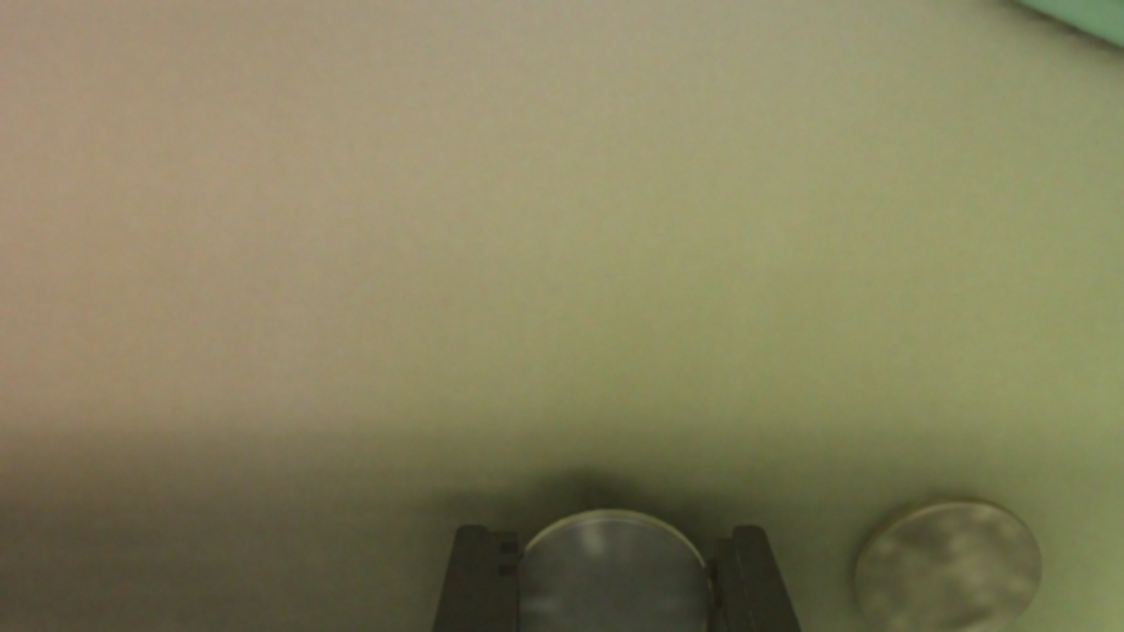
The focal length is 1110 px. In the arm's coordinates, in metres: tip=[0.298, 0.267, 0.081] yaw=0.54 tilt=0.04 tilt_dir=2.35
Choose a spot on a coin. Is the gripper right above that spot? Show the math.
Coin: pixel (919, 587)
Spot straight below the gripper: (606, 525)
Error right in the image ≈ 0.041 m
Error up in the image ≈ -0.007 m
Image right, in the arm's axes = (cos(yaw), sin(yaw)) = (cos(0.54), sin(0.54)) = (0.858, 0.514)
Image up, in the arm's axes = (-sin(yaw), cos(yaw)) = (-0.514, 0.858)
Move = error right × image right + error up × image up = 0.041 × (0.858, 0.514) + (-0.007) × (-0.514, 0.858) = (0.039, 0.015) m
New position = tip + move = (0.298, 0.267) + (0.039, 0.015) = (0.337, 0.282) m
Length of the move = √(0.039² + 0.015²) = 0.042 m
Lined up (within 0.02 m)? 0.042 ≥ 0.02, so no
